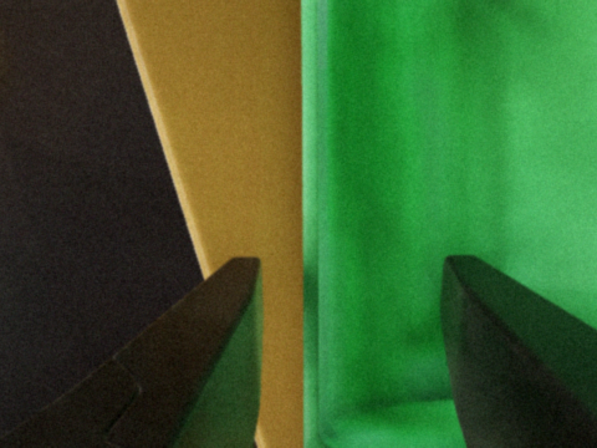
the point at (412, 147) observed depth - 13.1 cm.
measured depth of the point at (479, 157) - 13.3 cm.
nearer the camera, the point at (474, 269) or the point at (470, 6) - The point at (474, 269).
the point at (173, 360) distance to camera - 7.5 cm.
